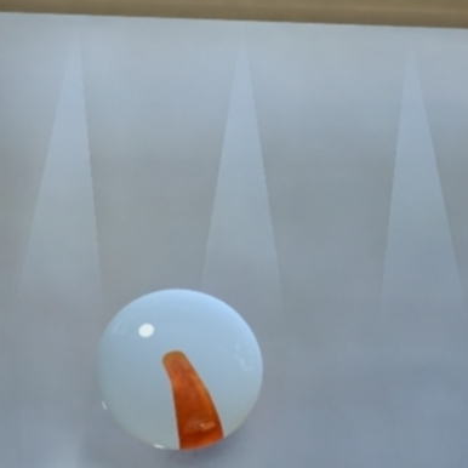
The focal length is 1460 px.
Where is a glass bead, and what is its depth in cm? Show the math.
Pixel: (197, 366)
Edge pixels: (94, 369), (263, 369)
Size in pixels = 263 - 94 = 169 px
Physical size ≈ 1.8 cm
Depth = focal length * physical size / size in pixels = 1460 * 1.8 / 169 = 15.6 cm
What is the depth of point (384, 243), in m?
0.17
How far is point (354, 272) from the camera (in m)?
0.17
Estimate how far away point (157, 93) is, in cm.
17.4
